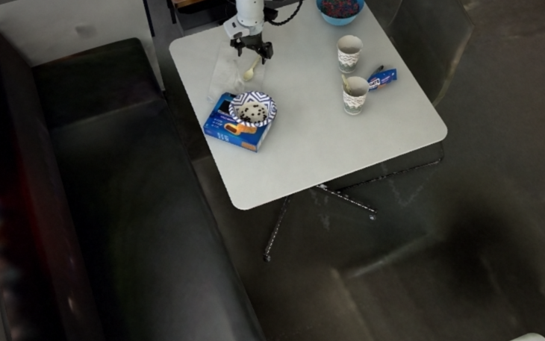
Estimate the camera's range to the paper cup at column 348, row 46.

229 cm

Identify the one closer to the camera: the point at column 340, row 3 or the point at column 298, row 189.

the point at column 298, row 189

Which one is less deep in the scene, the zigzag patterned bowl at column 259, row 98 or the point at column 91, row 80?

the zigzag patterned bowl at column 259, row 98

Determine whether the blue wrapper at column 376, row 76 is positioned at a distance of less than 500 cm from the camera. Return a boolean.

true

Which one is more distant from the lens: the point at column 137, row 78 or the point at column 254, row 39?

the point at column 137, row 78

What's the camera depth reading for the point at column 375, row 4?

352 cm

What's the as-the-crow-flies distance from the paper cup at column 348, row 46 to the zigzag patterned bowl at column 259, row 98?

38 cm

